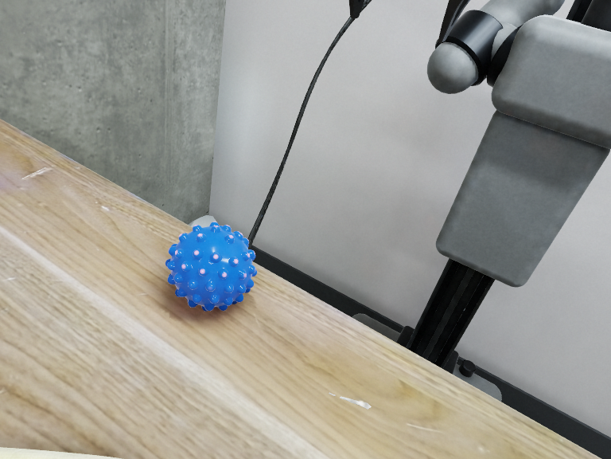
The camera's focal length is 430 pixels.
The blue spiky ball at 219,272 has a depth from the camera of 281 millimeters.
Comparing how far the spot at 71,167 and the spot at 585,143 are from the camera, the nearer is the spot at 71,167.
Between the spot at 354,1 and the blue spiky ball at 219,272, the distance is 304 millimeters.
From the look of it, the spot at 99,76 is 1039 millimeters from the camera.
